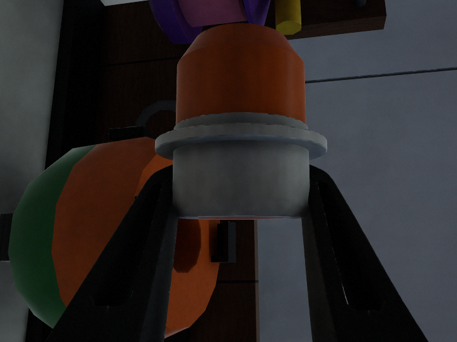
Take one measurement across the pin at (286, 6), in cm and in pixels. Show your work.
True size: about 1.7 cm
Opposite edges: (274, 7), (300, 6)
Size in the image = sqrt((300 - 274)^2 + (7 - 6)^2) = 26 px
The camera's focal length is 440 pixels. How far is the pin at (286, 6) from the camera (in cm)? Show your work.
Depth = focal length * true size / size in the image = 440 * 1.7 / 26 = 28.8 cm
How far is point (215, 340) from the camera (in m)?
0.31
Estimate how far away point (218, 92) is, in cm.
10.8
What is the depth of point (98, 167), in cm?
21.0
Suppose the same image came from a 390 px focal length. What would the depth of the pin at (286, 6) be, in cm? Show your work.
Depth = focal length * true size / size in the image = 390 * 1.7 / 26 = 25.5 cm
